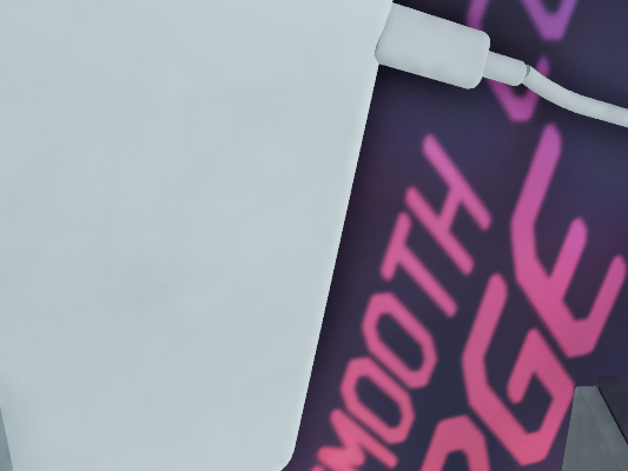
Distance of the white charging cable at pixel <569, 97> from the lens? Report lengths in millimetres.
Approx. 168 millimetres

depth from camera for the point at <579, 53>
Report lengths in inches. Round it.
Approx. 7 inches

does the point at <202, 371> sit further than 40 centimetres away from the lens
No

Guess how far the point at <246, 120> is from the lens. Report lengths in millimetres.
Approx. 148 millimetres

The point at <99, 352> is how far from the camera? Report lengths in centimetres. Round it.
Approx. 16 centimetres

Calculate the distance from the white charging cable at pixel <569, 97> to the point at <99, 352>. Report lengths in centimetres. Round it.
Approx. 11 centimetres

